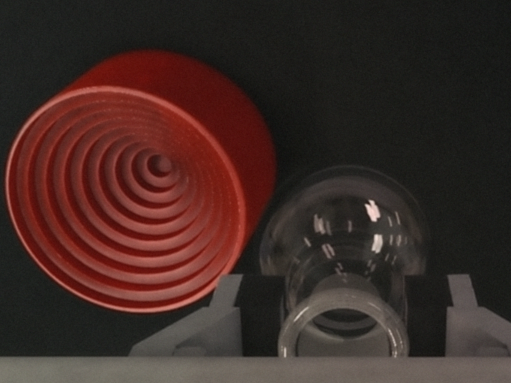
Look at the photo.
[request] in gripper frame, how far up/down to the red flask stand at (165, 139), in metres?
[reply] down by 0.010 metres
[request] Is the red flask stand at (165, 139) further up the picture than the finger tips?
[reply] yes
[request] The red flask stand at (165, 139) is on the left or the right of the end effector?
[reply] left
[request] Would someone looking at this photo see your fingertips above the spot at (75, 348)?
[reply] yes
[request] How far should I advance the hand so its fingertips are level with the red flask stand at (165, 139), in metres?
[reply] 0.148 metres
